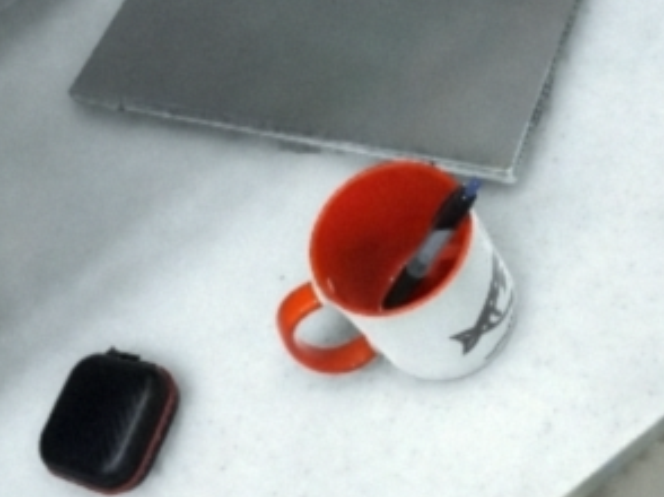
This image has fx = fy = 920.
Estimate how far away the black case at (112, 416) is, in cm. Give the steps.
Physical size: about 7.7 cm
Opposite edges: (81, 485), (140, 356)
Apparent size = sqrt((140 - 81)^2 + (485 - 356)^2) = 142 px
Distance from the camera = focal length * physical size / apparent size = 920 * 7.7 / 142 = 49.9 cm
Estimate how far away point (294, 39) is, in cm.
63.7
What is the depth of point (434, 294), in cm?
41.7
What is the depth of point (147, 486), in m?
0.525
